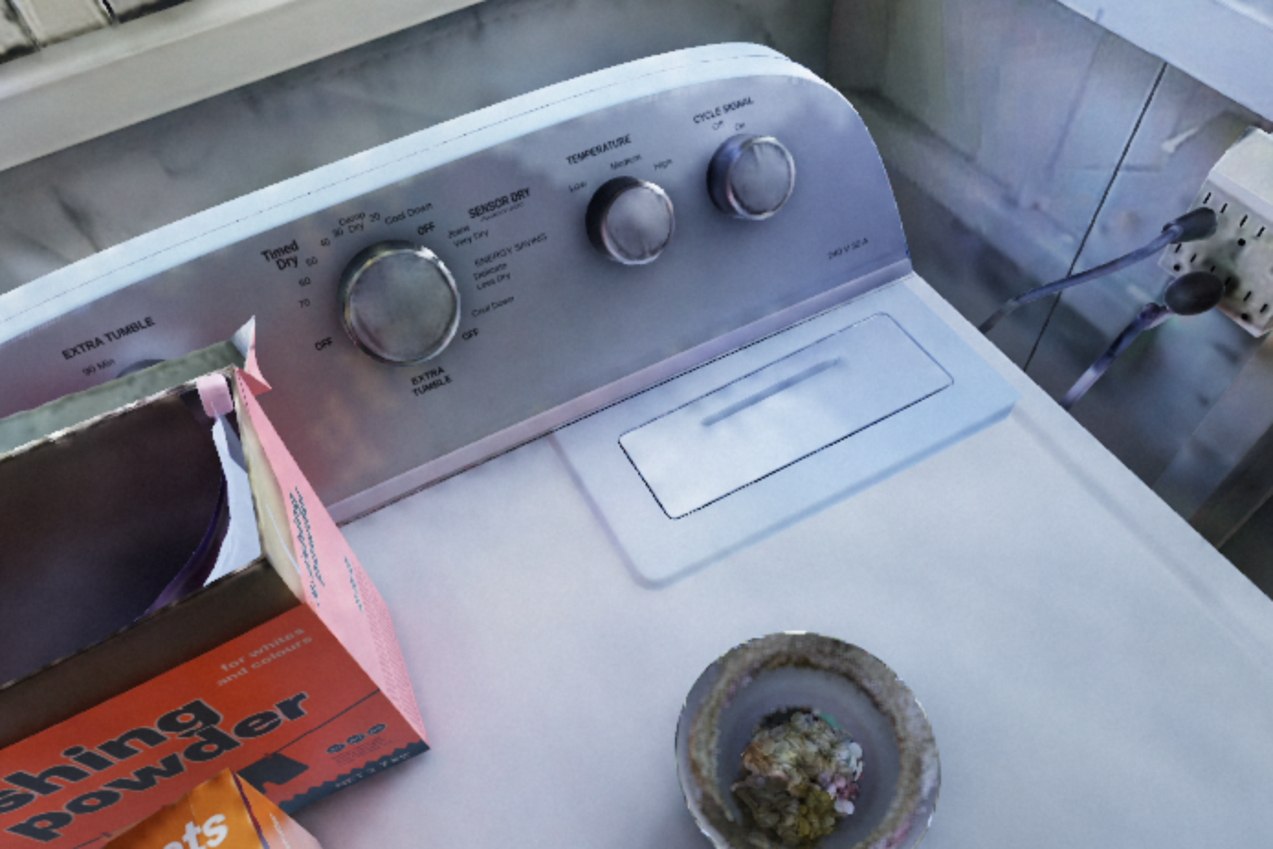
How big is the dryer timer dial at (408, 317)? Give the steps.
Physical size ≈ 7.2 cm
Opposite edges: (363, 249), (434, 356)
Apparent size = √((434 - 363)² + (356 - 249)²) = 128 px
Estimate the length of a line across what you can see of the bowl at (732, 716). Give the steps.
Physical size ≈ 12.3 cm
Opposite edges: (693, 819), (920, 705)
Apparent size = √((920 - 693)² + (819 - 705)²) = 254 px
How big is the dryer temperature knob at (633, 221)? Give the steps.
Physical size ≈ 5.6 cm
Opposite edges: (587, 206), (672, 235)
Apparent size = √((672 - 587)² + (235 - 206)²) = 90 px
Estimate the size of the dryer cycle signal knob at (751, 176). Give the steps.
Physical size ≈ 5.6 cm
Opposite edges: (706, 176), (794, 176)
Apparent size = 794 - 706 = 88 px
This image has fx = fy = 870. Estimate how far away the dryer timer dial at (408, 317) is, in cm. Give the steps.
Depth = focal length × physical size / apparent size = 870 × 7.2 / 128 = 48.9 cm
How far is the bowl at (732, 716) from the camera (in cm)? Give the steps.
Depth = focal length × physical size / apparent size = 870 × 12.3 / 254 = 42.1 cm
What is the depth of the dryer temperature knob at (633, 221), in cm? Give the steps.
Depth = focal length × physical size / apparent size = 870 × 5.6 / 90 = 54.1 cm
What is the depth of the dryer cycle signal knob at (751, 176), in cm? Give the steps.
Depth = focal length × physical size / apparent size = 870 × 5.6 / 88 = 55.4 cm
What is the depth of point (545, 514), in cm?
56.9
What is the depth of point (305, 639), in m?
0.355
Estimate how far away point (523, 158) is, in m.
0.519
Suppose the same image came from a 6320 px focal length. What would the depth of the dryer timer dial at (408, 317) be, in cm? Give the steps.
Depth = focal length × physical size / apparent size = 6320 × 7.2 / 128 = 355.5 cm
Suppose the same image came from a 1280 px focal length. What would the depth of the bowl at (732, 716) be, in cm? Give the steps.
Depth = focal length × physical size / apparent size = 1280 × 12.3 / 254 = 62.0 cm
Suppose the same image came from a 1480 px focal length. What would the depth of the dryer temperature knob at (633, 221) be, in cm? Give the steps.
Depth = focal length × physical size / apparent size = 1480 × 5.6 / 90 = 92.1 cm
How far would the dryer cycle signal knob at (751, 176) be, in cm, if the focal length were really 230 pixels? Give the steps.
Depth = focal length × physical size / apparent size = 230 × 5.6 / 88 = 14.6 cm
